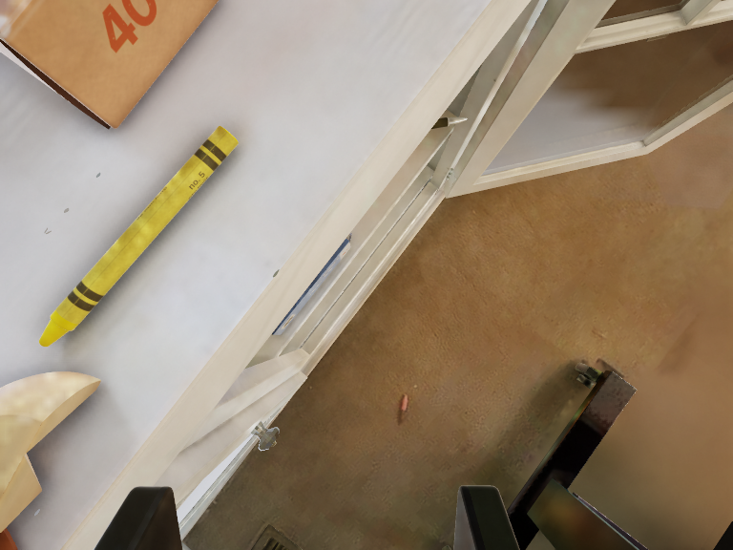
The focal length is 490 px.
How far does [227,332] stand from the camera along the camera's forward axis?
6.36 inches

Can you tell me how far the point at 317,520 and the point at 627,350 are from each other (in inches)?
34.32

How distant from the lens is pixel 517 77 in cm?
60.3

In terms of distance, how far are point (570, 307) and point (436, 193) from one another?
1.457 feet

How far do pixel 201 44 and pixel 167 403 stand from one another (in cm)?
12.2

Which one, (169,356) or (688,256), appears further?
(688,256)

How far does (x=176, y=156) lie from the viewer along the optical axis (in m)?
0.167

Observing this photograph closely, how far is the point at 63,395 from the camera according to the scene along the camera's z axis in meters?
0.143

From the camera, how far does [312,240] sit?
16.9 centimetres

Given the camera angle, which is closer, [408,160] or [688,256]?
[408,160]

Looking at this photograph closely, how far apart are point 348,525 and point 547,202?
94.5cm

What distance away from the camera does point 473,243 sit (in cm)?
126.3

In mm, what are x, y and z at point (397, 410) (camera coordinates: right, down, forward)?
(77, 333, 1217)

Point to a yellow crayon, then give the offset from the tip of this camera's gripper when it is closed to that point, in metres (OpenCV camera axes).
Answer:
(97, 288), offset (-0.075, -0.044, 0.054)

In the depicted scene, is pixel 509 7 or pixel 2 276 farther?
pixel 509 7

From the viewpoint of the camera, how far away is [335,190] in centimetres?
16.6

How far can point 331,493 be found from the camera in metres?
1.197

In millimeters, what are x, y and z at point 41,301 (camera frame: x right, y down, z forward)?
(-107, 9, 163)
